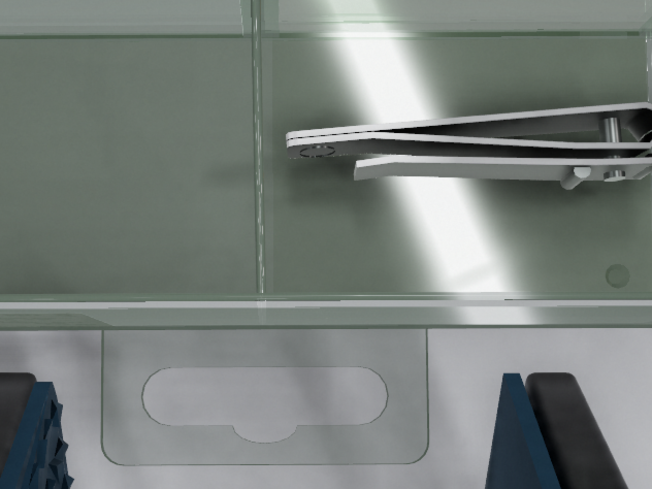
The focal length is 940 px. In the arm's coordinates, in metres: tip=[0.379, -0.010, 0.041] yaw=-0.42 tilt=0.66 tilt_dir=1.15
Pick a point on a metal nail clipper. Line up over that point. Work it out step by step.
Metal nail clipper: at (432, 137)
Going straight down, the gripper lands at: (281, 427)
Gap right in the image ≈ 0.023 m
Gap up in the image ≈ 0.043 m
Image right, in the arm's axes = (cos(yaw), sin(yaw)) = (cos(-0.42), sin(-0.42)) = (0.913, -0.408)
Image up, in the arm's axes = (-sin(yaw), cos(yaw)) = (0.408, 0.913)
Move = gap right × image right + gap up × image up = 0.023 × (0.913, -0.408) + 0.043 × (0.408, 0.913) = (0.039, 0.030) m
Target = tip + move = (0.379, -0.010) + (0.039, 0.030) = (0.418, 0.020) m
Distance to move = √(0.039² + 0.030²) = 0.049 m
Lined up before moving (within 0.02 m)? 0.049 ≥ 0.02, so no
